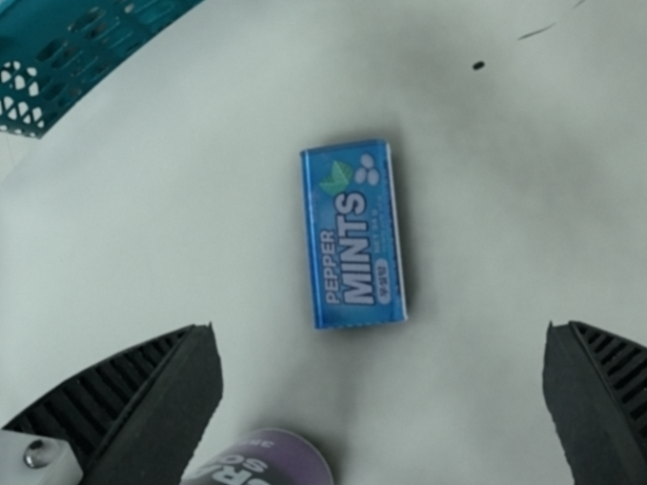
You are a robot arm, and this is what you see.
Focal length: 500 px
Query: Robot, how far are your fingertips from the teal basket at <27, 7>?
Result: Roughly 278 mm
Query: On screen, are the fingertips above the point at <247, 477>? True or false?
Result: True
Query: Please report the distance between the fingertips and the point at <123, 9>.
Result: Roughly 287 mm
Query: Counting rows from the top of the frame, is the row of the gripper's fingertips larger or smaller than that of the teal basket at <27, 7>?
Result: Larger
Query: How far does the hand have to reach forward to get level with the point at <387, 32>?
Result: Roughly 149 mm
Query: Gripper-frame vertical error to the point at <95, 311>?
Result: 37 mm down
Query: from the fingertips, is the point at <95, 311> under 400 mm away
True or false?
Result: True
